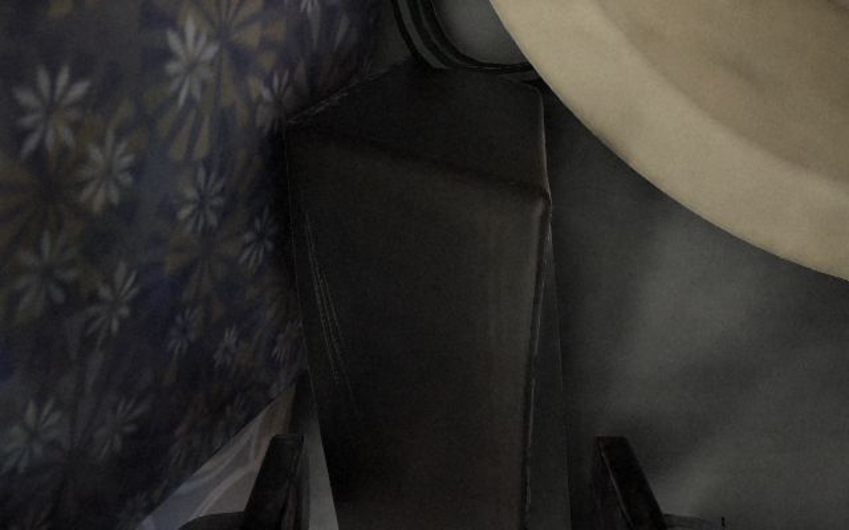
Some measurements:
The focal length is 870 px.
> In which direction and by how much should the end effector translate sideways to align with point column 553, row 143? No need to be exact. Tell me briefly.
2 cm to the right.
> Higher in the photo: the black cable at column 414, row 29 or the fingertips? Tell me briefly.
The black cable at column 414, row 29 is higher in the photo.
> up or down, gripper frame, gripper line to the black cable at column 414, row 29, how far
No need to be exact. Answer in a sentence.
Jog 9 cm up.
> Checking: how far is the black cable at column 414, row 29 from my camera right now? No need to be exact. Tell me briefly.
Looks like 17 cm.
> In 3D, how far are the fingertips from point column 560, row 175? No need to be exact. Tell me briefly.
7 cm.
